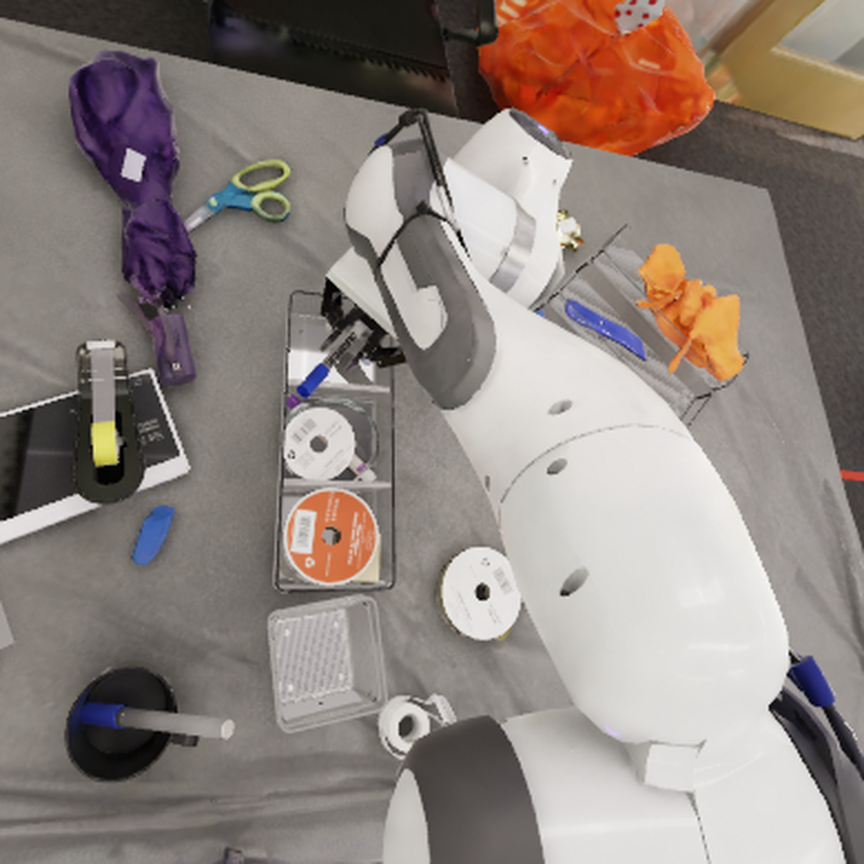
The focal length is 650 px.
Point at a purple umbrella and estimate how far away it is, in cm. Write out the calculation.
Location: (111, 109)
Edge pixels: (113, 51), (164, 385)
Size in the image = √((164 - 113)² + (385 - 51)²) = 338 px
Real size ≈ 38.7 cm
Distance = focal length × real size / size in the image = 650 × 38.7 / 338 = 74.4 cm
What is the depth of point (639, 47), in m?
1.901
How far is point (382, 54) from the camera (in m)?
1.351
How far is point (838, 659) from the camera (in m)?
0.917
